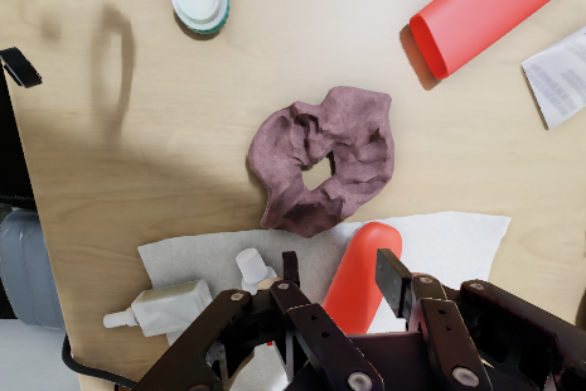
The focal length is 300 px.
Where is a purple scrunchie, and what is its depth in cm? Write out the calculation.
Position in the image: (316, 129)
Edges: (255, 175), (394, 148)
Size in the image = sqrt((394 - 255)^2 + (175 - 148)^2) = 142 px
True size ≈ 9.2 cm
Depth = focal length * true size / size in the image = 300 * 9.2 / 142 = 19.4 cm
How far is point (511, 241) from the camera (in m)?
0.24
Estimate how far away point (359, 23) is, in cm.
18.4
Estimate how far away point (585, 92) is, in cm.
19.6
